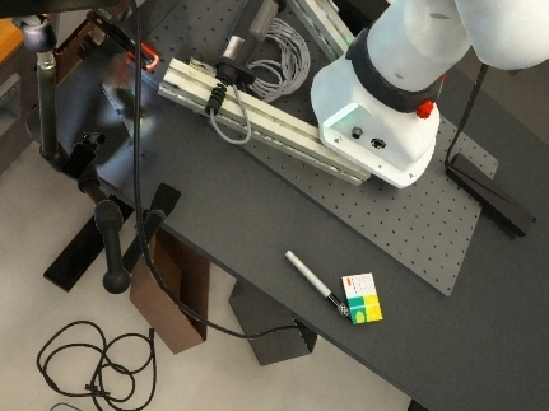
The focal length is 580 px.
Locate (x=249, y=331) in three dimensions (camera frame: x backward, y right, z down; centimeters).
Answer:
(-149.6, -6.4, 32.4)

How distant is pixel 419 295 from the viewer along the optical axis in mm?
896

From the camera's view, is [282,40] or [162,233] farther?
[162,233]

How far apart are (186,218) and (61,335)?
2.421 ft

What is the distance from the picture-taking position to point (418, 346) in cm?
86.5

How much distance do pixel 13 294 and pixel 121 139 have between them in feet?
2.43

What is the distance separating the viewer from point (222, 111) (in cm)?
81.6

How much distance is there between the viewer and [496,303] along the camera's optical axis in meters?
0.95

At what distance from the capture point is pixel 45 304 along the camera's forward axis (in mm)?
1375

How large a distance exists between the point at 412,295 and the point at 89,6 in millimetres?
618

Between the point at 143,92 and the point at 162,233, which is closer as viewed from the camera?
the point at 143,92

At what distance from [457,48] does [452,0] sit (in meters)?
0.06

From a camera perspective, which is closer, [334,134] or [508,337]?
[334,134]

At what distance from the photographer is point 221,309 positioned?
5.004ft

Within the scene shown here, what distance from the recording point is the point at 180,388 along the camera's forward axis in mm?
1424

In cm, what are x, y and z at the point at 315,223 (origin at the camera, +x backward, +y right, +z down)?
(-86.6, 6.2, 2.7)

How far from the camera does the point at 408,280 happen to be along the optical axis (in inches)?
35.32
